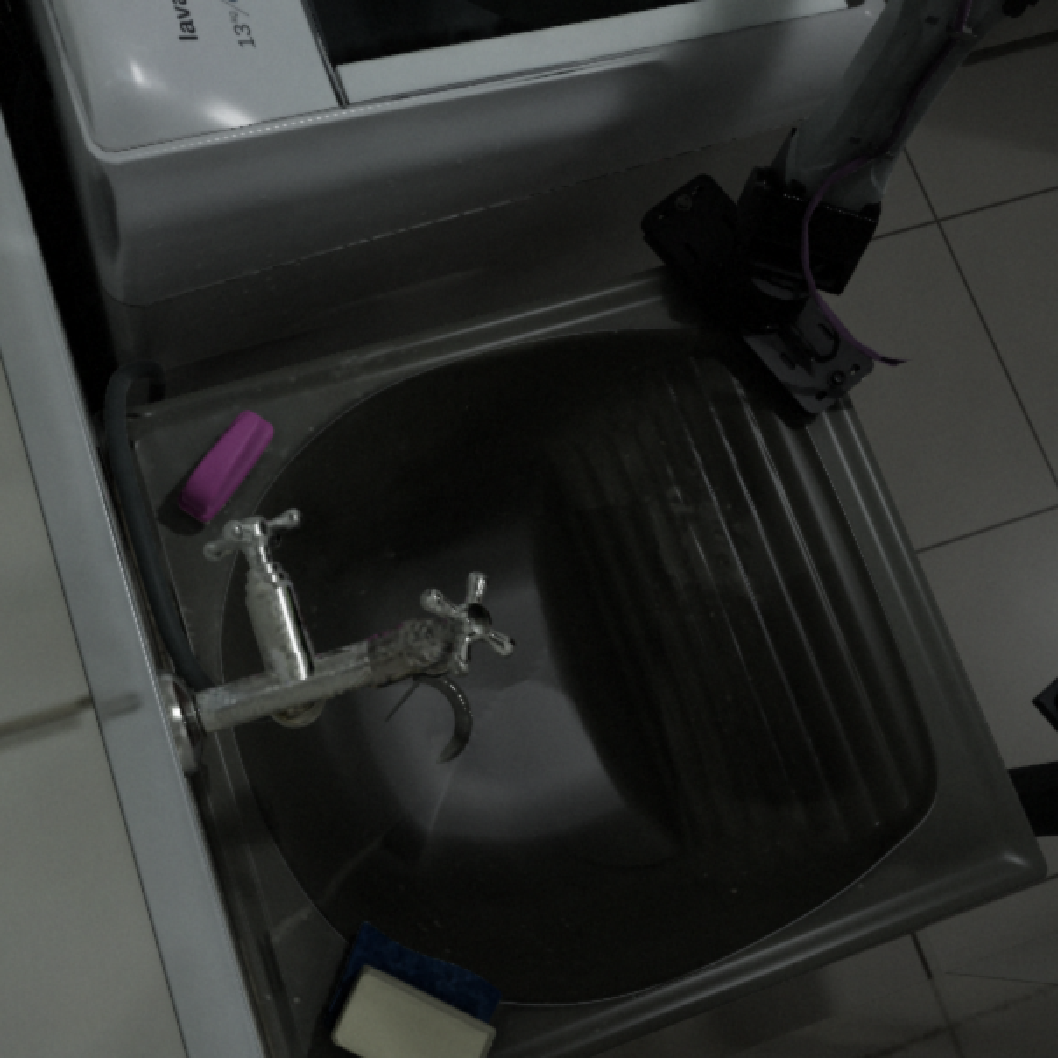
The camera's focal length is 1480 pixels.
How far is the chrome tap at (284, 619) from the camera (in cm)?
81.9
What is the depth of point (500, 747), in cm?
118.9
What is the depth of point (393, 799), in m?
1.158
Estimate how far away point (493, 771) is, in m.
1.182
